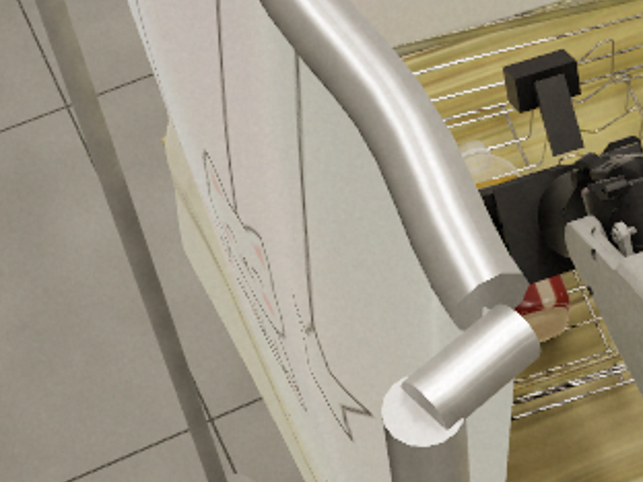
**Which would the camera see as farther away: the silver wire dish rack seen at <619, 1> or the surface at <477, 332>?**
silver wire dish rack seen at <619, 1>

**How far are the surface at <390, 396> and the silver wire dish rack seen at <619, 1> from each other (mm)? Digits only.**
918

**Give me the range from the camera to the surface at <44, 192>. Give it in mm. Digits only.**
2319

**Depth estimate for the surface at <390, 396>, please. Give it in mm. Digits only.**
414

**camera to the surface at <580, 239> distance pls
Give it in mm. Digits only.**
864

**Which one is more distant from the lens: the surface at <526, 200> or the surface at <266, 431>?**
surface at <266, 431>

